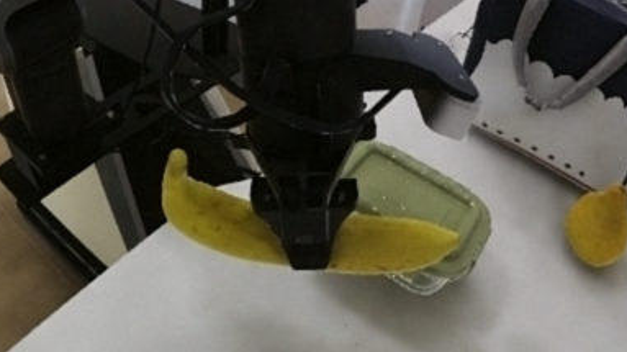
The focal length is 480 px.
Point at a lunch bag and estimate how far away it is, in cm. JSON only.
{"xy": [595, 100], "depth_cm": 39.3}
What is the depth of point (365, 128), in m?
0.25
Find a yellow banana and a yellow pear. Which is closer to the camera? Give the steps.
Yellow banana: at (197, 212), depth ≈ 27.1 cm
Yellow pear: at (586, 230), depth ≈ 38.6 cm
Compare the depths: 27.1 < 38.6
Closer: yellow banana
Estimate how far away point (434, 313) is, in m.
0.38
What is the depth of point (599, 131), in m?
0.41
